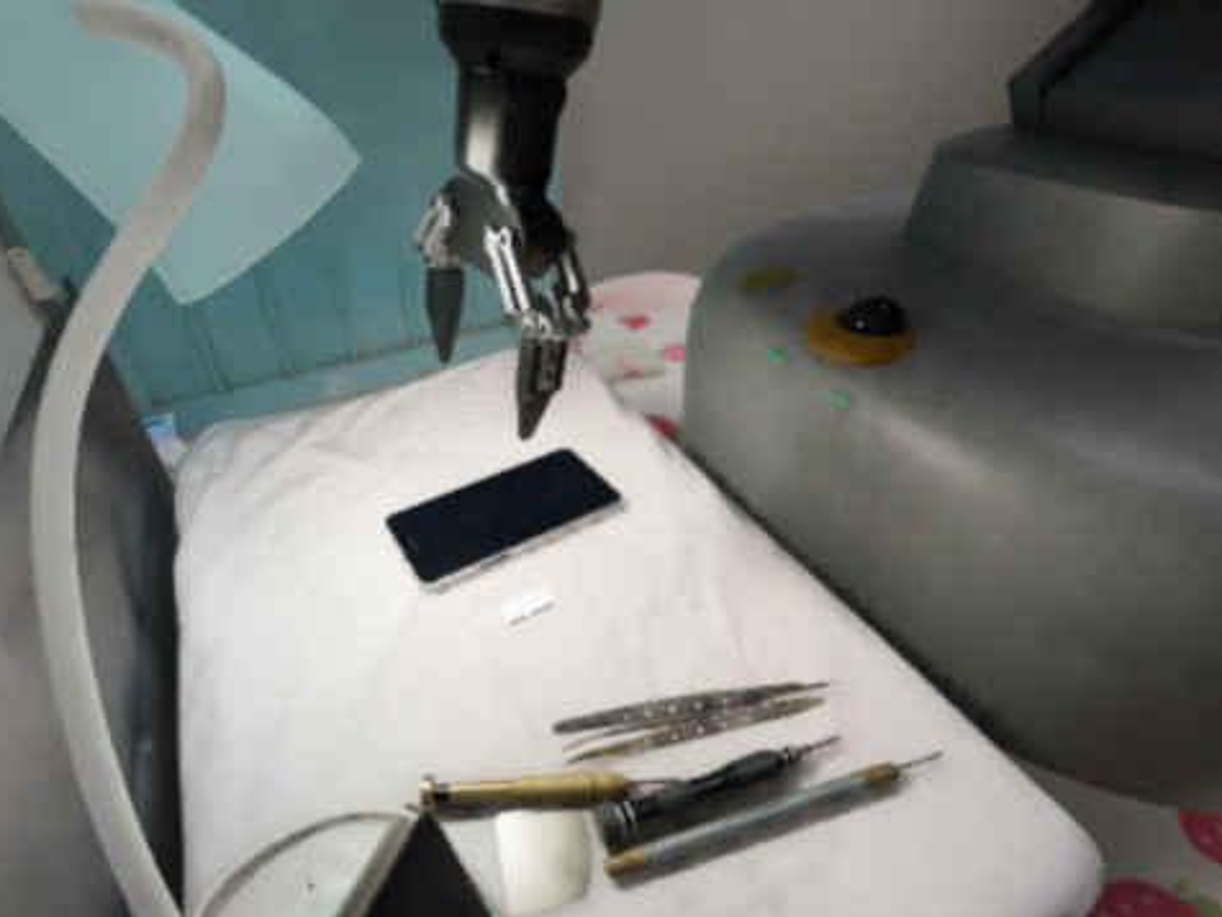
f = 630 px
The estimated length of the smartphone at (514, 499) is 15.0 cm.
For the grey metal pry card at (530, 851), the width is 3.7 cm.
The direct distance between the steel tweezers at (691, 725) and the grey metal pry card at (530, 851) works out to 9.5 cm.
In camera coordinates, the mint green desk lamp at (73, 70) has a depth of 17.5 cm.
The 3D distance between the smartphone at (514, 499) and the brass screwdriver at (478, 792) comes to 20.2 cm.
